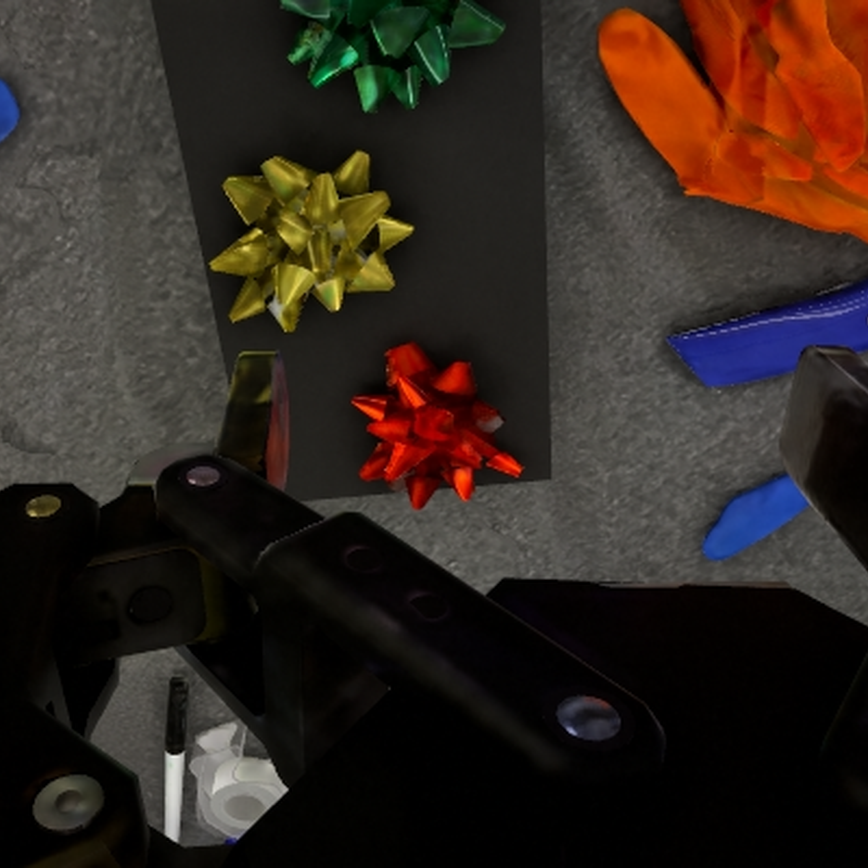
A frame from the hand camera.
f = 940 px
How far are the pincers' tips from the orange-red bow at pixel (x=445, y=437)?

20.3 centimetres.

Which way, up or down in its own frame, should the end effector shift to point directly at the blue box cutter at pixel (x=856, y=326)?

Down.

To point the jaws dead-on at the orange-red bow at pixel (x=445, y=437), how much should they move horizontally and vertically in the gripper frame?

Right: 0.8 centimetres, then down: 10.9 centimetres.

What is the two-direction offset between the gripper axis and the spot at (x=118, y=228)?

Left: 13.4 centimetres, then down: 4.9 centimetres.

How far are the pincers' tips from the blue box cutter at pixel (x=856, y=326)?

30.7 centimetres.

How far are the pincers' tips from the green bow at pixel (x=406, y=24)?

17.0 centimetres.

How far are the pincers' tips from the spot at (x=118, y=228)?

28.9 centimetres.

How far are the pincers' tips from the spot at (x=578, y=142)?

25.4 centimetres.

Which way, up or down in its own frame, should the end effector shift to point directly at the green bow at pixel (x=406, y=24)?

Up.

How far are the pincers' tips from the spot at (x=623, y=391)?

29.4 centimetres.

